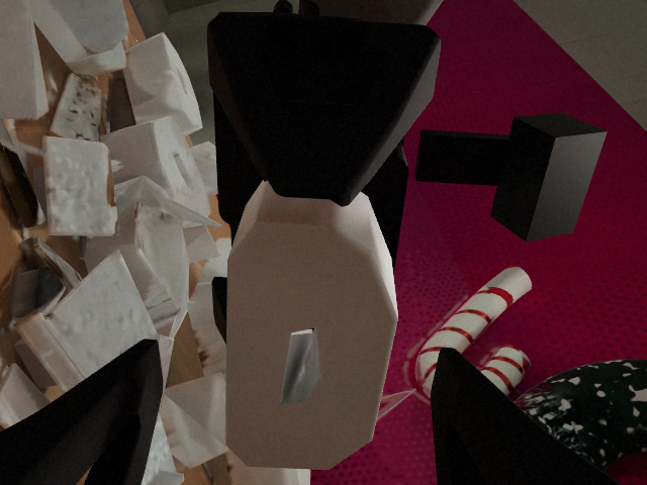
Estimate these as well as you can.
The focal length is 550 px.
### The spot at (x=143, y=353) — depth?
(1) 104 mm
(2) 56 mm
(1) 104 mm

### Where along the depth axis is the styrofoam offcut located at (x=79, y=171), counting from the camera?
(1) 393 mm
(2) 571 mm
(3) 271 mm
(3) 271 mm

### Along the viewing direction, how far away is the spot at (x=302, y=456)?
(1) 443 mm
(2) 243 mm
(3) 134 mm
(3) 134 mm

